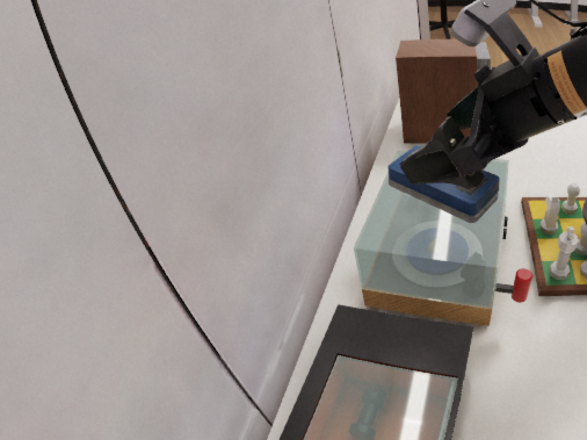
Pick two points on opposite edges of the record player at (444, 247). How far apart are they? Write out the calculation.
Actual span ≈ 14.0 cm
Edge pixels: (355, 257), (502, 241)
Span in pixels = √((502 - 355)² + (257 - 241)²) = 148 px
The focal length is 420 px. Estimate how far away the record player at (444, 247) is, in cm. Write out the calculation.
Depth = focal length · actual span / span in pixels = 420 · 14.0 / 148 = 39.7 cm
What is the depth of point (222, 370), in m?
0.312
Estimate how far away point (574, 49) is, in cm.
25.6
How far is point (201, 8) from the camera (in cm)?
25.9
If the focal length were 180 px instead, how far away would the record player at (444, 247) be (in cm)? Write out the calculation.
Depth = focal length · actual span / span in pixels = 180 · 14.0 / 148 = 17.0 cm
